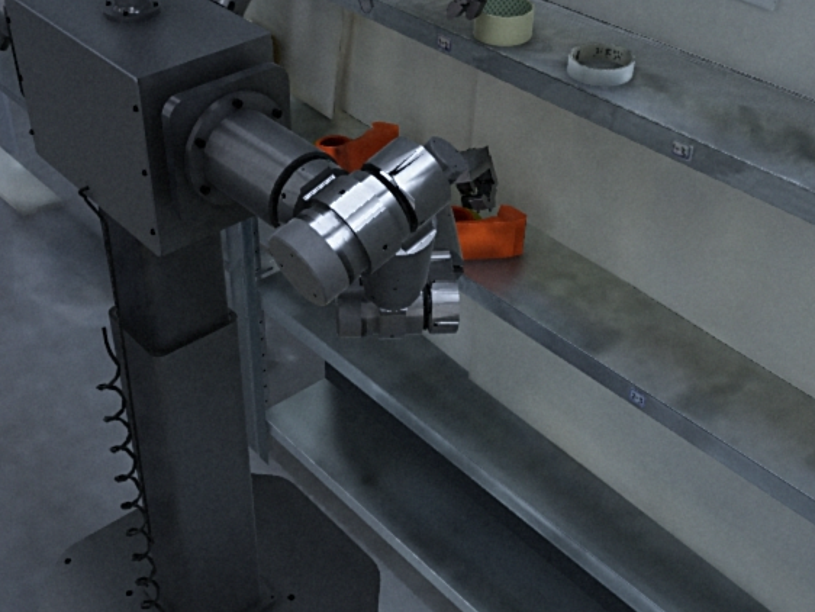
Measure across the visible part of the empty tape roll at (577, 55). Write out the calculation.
Physical size ≈ 8.3 cm
Edge pixels: (568, 59), (633, 69)
Size in the image = √((633 − 568)² + (69 − 59)²) = 66 px
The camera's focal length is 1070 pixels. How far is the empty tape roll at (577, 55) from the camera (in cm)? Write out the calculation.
Distance = focal length × physical size / size in the image = 1070 × 8.3 / 66 = 134.6 cm
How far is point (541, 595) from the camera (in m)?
2.195
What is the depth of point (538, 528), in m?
1.872
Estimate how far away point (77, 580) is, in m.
1.932
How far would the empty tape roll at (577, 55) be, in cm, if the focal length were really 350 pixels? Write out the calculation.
Distance = focal length × physical size / size in the image = 350 × 8.3 / 66 = 44.0 cm
